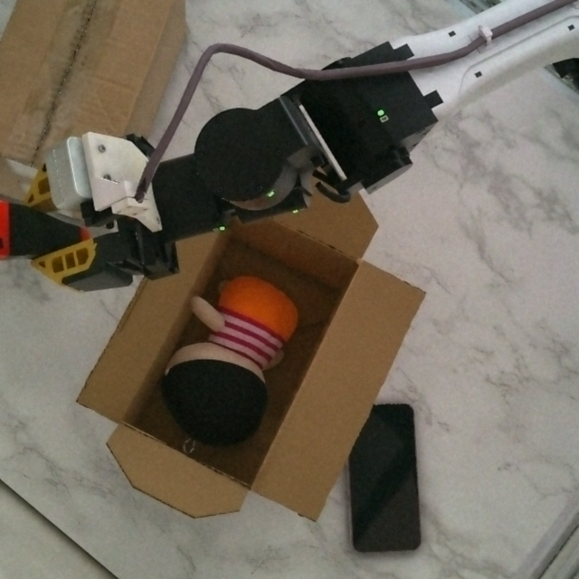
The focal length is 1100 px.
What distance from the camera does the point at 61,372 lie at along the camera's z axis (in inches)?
44.19

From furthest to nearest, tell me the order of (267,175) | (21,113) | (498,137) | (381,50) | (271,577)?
1. (498,137)
2. (271,577)
3. (21,113)
4. (381,50)
5. (267,175)

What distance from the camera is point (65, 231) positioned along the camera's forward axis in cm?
80.9

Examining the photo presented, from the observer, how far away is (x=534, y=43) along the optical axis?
0.771 metres

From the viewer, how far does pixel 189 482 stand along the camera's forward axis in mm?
934

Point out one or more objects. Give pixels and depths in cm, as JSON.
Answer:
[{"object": "black phone", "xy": [390, 427], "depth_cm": 112.9}, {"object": "plush doll", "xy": [207, 376], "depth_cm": 102.9}]

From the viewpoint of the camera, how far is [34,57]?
3.301 feet

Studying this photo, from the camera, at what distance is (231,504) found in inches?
36.75

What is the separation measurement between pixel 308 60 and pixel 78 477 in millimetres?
508

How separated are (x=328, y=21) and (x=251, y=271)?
0.296m

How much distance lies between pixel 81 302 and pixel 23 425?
138 mm

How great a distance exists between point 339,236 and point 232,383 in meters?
0.173

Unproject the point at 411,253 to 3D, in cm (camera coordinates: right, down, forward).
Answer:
(13.0, -3.8, 117.2)

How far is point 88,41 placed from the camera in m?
1.014

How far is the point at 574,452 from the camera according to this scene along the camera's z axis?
3.768ft

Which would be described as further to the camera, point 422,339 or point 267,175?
point 422,339

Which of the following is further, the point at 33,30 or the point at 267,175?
the point at 33,30

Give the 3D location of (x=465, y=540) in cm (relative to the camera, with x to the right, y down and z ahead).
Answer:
(18.1, 25.8, 112.4)
